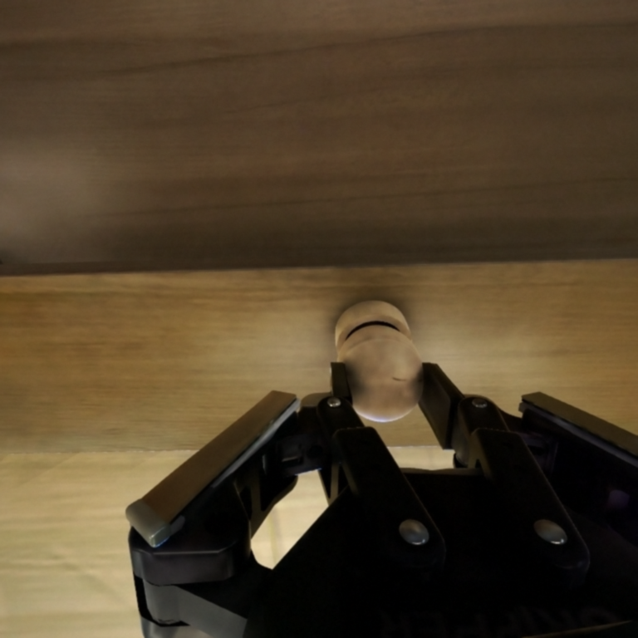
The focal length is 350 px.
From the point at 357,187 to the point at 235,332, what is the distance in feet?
0.534

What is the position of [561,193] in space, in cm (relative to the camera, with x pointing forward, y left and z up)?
(28.8, -20.0, 10.3)

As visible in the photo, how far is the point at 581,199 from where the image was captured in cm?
29.1

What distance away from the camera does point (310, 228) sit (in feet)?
0.996

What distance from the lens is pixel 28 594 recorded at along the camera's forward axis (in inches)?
9.54

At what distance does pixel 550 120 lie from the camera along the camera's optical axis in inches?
10.26

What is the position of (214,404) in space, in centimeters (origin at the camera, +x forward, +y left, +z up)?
(23.6, 7.0, -5.7)

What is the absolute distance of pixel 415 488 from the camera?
84 millimetres

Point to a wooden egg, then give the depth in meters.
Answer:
(376, 375), 0.148 meters

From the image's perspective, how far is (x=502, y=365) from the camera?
21.7cm

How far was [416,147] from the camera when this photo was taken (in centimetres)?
27.0

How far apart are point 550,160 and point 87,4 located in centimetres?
34.5

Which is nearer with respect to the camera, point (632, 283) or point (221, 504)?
point (221, 504)

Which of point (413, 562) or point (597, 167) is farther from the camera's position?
point (597, 167)

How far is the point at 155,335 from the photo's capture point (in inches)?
8.07

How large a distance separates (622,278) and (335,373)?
0.164 metres

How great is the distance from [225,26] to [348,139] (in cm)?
10.8

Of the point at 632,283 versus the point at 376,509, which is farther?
the point at 632,283
